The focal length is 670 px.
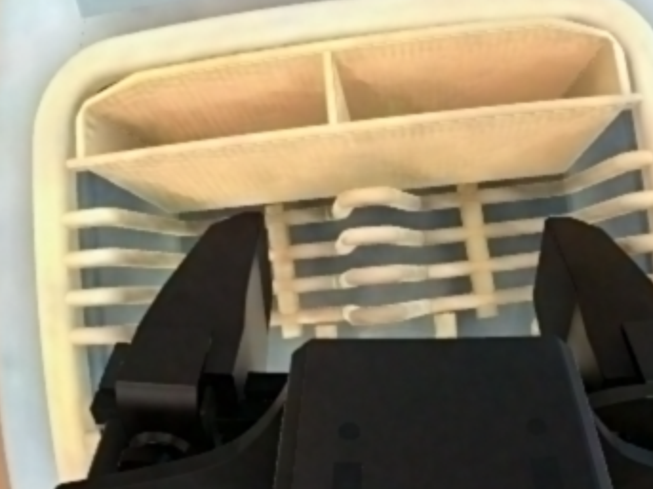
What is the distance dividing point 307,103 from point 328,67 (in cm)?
2.2

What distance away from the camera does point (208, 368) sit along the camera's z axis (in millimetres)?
95

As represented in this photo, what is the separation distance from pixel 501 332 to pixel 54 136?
0.122 m

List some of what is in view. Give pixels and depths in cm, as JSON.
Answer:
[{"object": "yellow dish rack", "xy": [490, 99], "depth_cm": 15.1}]

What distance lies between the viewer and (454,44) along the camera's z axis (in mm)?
126

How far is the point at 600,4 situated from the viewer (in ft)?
0.388

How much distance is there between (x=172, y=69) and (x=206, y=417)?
7.1cm

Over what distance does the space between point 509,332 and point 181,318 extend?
0.103 metres

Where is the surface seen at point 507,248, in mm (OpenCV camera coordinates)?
(49, 1, 178)

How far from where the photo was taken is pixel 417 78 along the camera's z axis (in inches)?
5.47

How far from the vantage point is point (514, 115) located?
0.396ft

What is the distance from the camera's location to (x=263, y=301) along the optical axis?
128 millimetres

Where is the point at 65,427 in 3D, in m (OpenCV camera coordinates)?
(-0.053, 0.038, 0.128)

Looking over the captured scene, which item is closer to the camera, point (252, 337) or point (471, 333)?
point (252, 337)

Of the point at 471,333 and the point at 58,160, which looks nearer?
the point at 58,160

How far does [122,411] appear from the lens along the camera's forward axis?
91 mm

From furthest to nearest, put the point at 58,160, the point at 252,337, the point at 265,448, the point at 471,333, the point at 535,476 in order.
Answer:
the point at 471,333
the point at 58,160
the point at 252,337
the point at 265,448
the point at 535,476

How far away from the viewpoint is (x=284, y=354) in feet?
0.604
